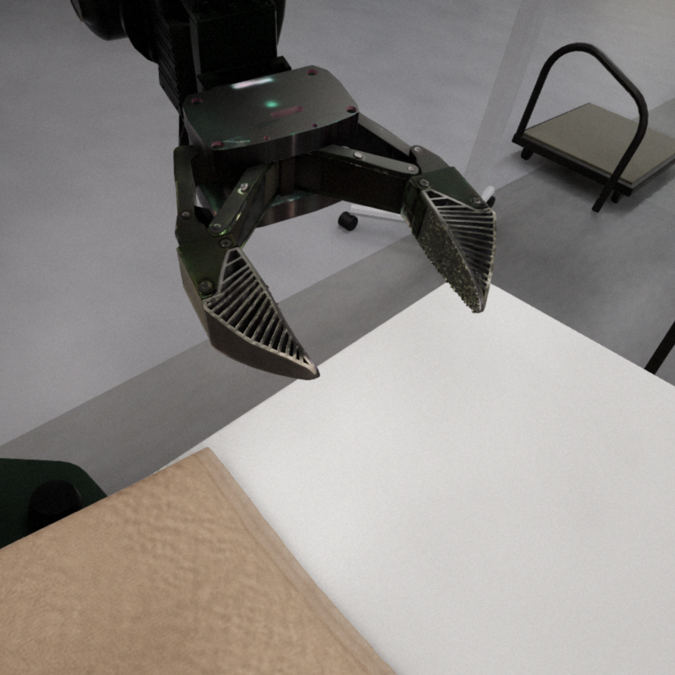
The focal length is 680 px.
What's the z-distance of the spot at (567, 380) from the camera?
about 1.9 feet

Work out how far the spot at (147, 375) is from the camera's viewpoint.
about 5.2 feet

Okay, how far behind the spot at (109, 548) does the spot at (0, 293) sit?
about 4.4 feet

